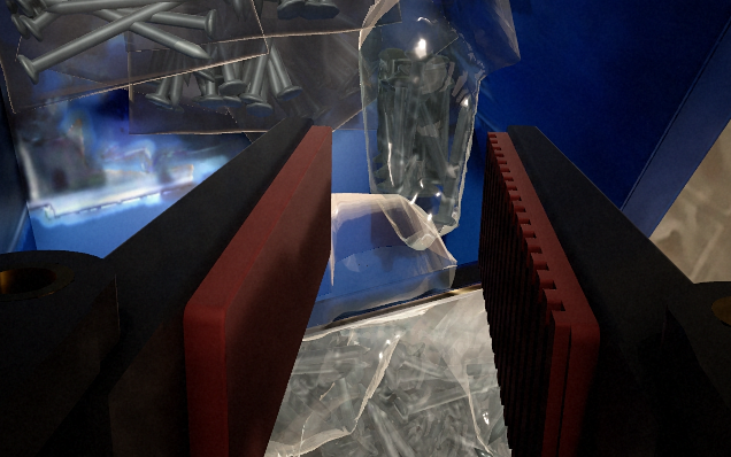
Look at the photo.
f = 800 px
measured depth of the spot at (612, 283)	62 millimeters
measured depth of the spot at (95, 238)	224 millimeters
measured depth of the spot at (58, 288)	46 millimeters
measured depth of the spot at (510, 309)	83 millimeters
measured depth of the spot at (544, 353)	62 millimeters
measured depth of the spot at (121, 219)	225 millimeters
